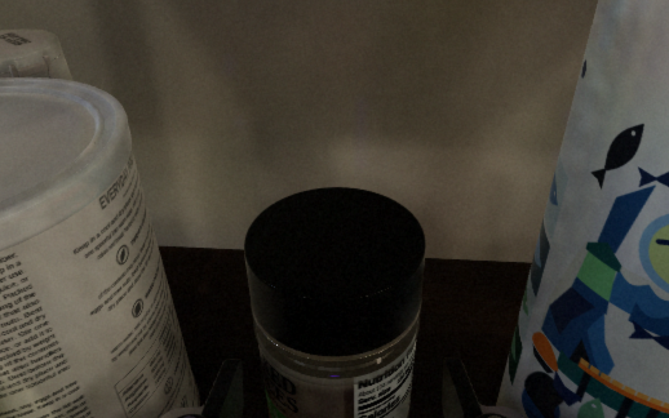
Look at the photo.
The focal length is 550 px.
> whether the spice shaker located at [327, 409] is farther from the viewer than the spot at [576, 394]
yes
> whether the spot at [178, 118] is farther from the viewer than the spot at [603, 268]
yes
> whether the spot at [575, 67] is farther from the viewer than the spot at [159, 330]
yes
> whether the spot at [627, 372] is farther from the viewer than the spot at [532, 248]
no
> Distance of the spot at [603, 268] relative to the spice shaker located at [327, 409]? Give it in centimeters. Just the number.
9.2
